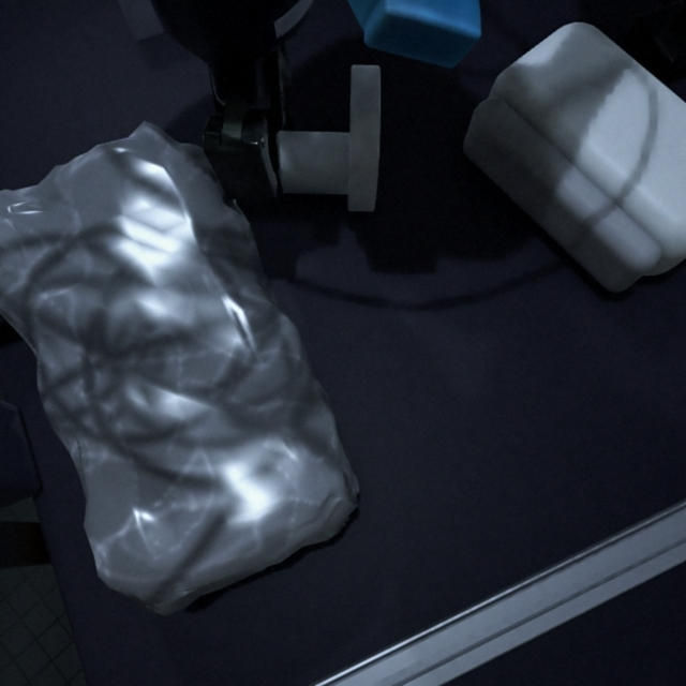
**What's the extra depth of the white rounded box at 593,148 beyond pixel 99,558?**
0.080m

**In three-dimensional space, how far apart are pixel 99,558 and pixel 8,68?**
0.394m

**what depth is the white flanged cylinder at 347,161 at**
0.414m

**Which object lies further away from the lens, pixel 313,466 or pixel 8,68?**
pixel 8,68

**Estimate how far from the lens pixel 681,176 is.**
0.374m

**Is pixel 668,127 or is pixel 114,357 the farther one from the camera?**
pixel 668,127

